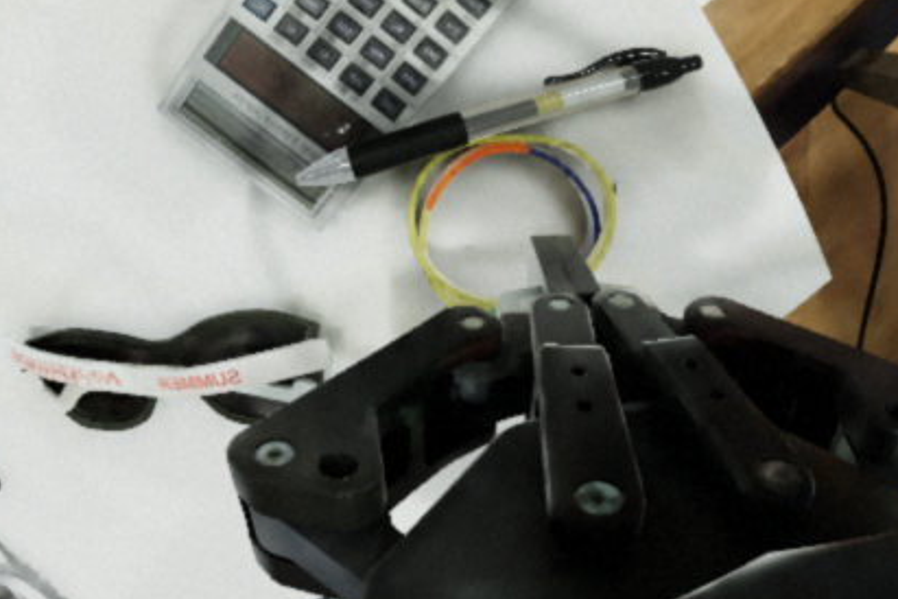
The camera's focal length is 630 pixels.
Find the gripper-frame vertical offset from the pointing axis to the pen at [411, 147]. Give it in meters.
up 0.025 m
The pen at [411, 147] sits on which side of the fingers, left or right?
left
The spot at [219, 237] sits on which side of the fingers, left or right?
left
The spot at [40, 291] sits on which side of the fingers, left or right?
left
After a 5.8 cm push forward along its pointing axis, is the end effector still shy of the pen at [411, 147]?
no
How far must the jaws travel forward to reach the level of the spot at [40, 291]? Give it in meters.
0.050 m
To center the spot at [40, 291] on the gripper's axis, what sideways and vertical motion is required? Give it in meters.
left 0.194 m, down 0.036 m
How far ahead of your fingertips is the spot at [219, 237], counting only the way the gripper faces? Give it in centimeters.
5.3 cm
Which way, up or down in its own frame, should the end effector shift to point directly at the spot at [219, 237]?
down
